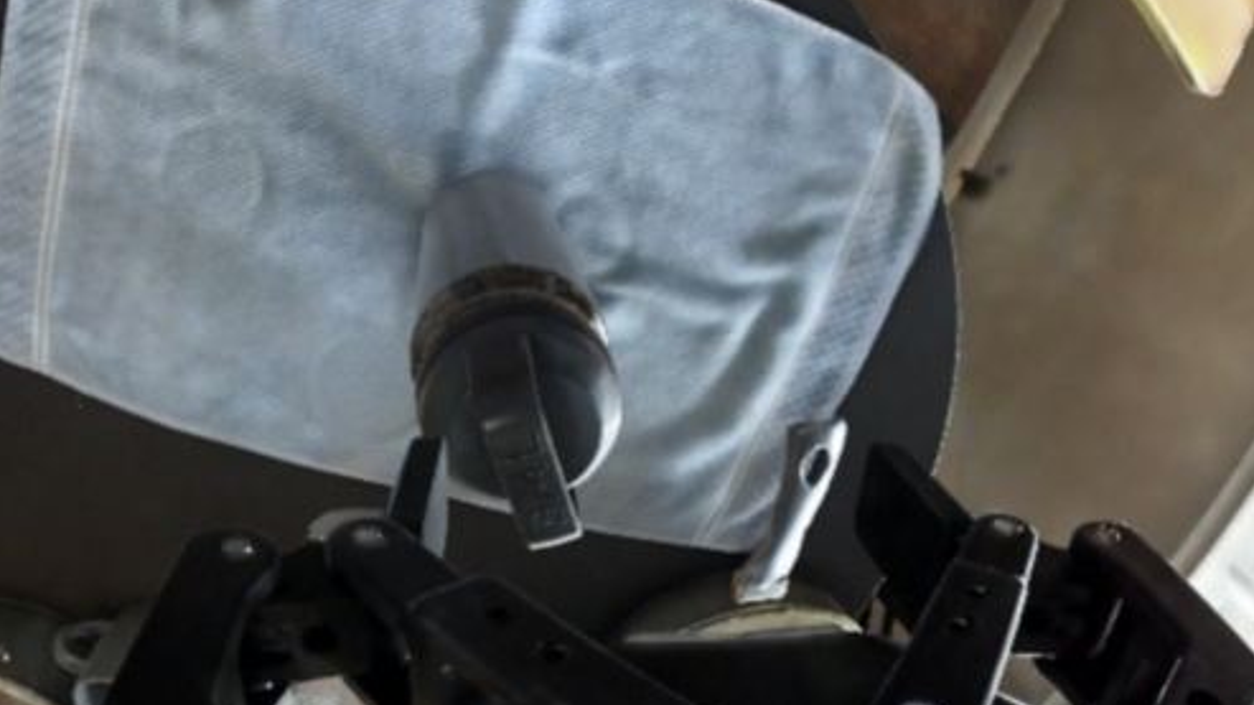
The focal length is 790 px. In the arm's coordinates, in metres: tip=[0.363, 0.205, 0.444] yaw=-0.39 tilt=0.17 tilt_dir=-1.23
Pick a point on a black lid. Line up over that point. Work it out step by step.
Black lid: at (543, 372)
Spot straight below the gripper: (516, 149)
Error right in the picture ≈ -0.011 m (measured parallel to the ground, though from here the point appears right of the landing spot)
Error up in the picture ≈ -0.028 m
Picture right, in the arm's axes = (cos(yaw), sin(yaw)) = (cos(-0.39), sin(-0.39)) = (0.925, -0.380)
Picture up, in the arm's axes = (-sin(yaw), cos(yaw)) = (0.380, 0.925)
Move = error right * picture right + error up * picture up = -0.011 * (0.925, -0.380) + (-0.028) * (0.380, 0.925) = (-0.021, -0.022) m
New position = tip + move = (0.363, 0.205) + (-0.021, -0.022) = (0.342, 0.183) m
Length of the move = sqrt((-0.021)^2 + (-0.022)^2) = 0.030 m
Lined up to begin with (within 0.02 m)? 0.030 >= 0.02, so no
